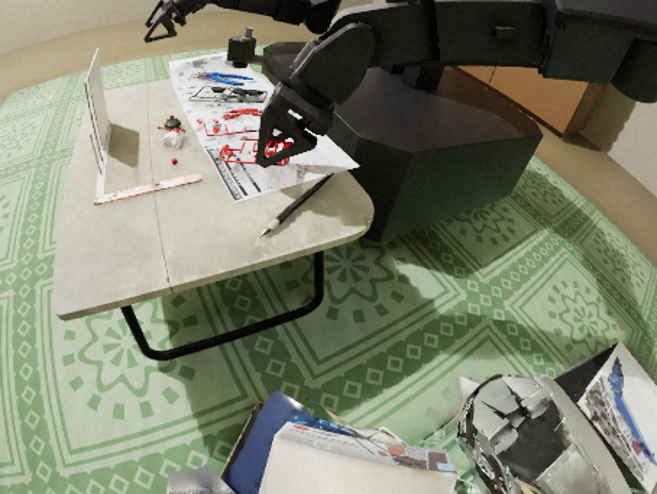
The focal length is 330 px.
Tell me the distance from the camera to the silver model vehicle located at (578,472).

Close to 0.297 m.

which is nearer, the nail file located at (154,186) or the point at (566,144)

I'd say the nail file located at (154,186).

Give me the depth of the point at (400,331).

It's about 0.545 m away.

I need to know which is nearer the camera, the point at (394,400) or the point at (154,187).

That's the point at (154,187).

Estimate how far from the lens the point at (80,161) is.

Roughly 0.363 m.

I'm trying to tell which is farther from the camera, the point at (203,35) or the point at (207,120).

The point at (203,35), by depth.

